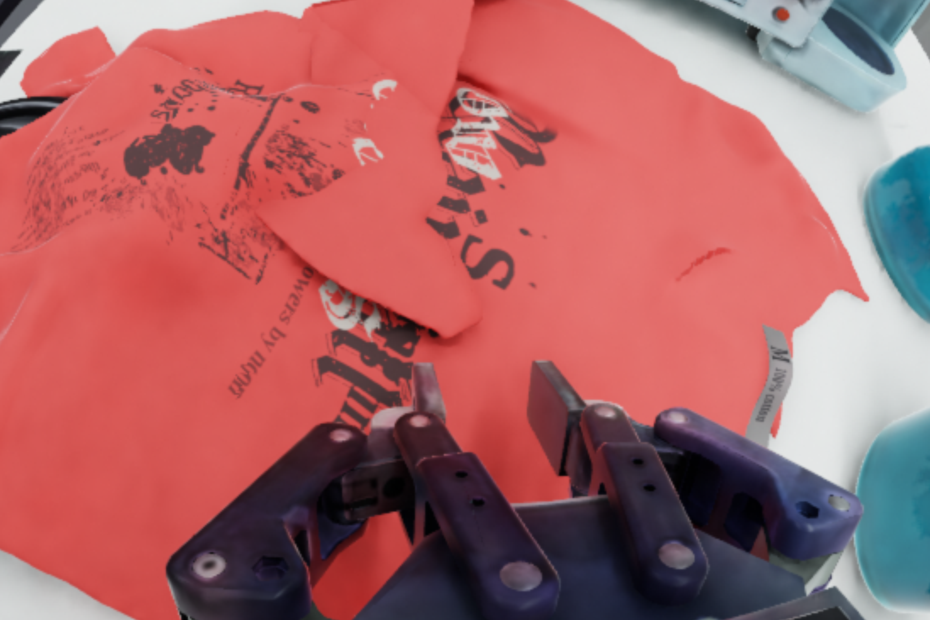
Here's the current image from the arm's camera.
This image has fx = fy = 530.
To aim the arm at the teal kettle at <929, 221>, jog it 11 inches to the right and 3 inches up.
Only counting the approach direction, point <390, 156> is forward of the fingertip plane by 3 inches.
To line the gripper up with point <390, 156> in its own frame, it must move 3 inches up.
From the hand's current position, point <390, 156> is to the left.
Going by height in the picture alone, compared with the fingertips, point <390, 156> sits higher.
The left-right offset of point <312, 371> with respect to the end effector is 2 inches to the left.
